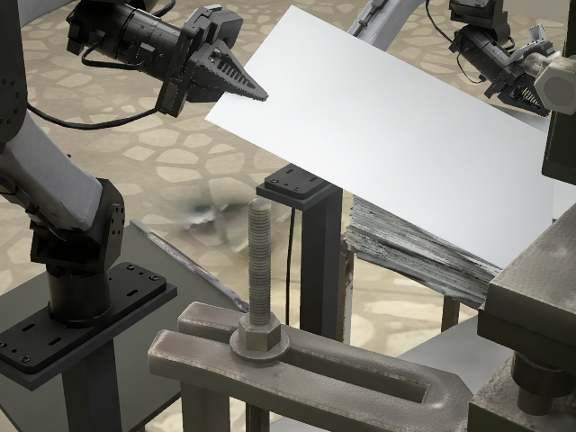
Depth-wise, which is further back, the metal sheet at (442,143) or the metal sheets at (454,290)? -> the metal sheets
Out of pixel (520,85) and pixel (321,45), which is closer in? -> pixel (321,45)
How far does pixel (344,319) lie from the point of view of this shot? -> roughly 164.4 centimetres
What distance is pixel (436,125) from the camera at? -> roughly 106.7 centimetres
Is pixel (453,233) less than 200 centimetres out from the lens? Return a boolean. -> true
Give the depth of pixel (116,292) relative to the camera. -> roughly 103.5 centimetres
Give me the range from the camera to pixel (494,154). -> roughly 106.7 centimetres
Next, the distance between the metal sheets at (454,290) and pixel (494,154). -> roughly 41.2 centimetres
